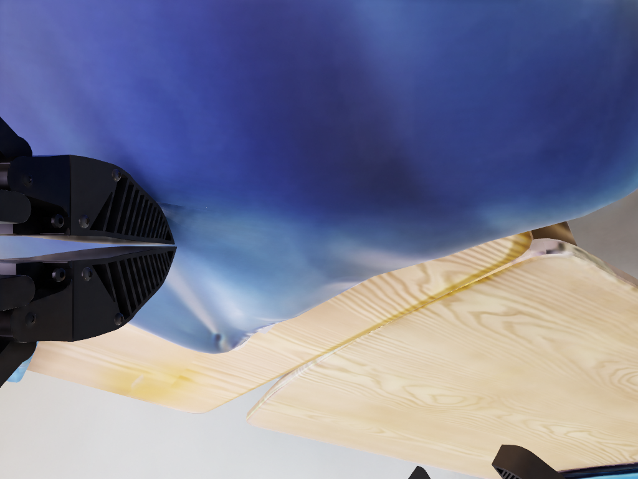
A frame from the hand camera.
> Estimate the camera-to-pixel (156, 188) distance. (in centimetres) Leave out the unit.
16.0
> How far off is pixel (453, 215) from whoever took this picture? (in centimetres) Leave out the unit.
14.8
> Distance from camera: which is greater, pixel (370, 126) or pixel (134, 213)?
pixel (134, 213)
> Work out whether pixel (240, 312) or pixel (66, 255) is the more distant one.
pixel (240, 312)
